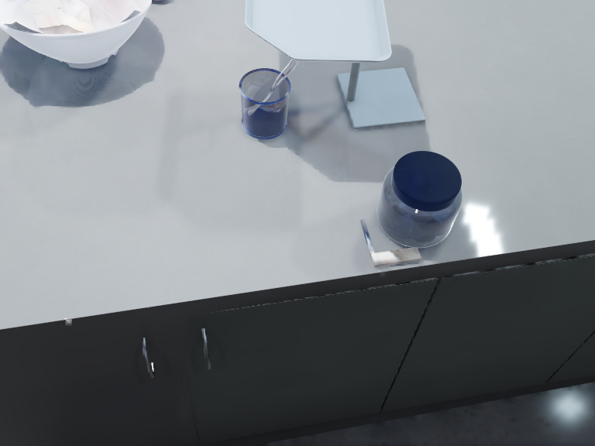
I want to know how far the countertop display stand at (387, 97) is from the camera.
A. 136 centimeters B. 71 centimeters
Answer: A
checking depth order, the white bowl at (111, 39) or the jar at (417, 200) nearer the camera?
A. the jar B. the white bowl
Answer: A
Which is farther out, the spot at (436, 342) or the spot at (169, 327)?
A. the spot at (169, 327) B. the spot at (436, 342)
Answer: B
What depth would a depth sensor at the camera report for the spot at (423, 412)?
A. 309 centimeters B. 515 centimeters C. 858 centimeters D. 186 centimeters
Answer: D
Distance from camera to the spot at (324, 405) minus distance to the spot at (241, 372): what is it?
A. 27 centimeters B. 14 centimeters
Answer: A
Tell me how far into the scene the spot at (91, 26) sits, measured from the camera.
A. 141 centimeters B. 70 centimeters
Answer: A
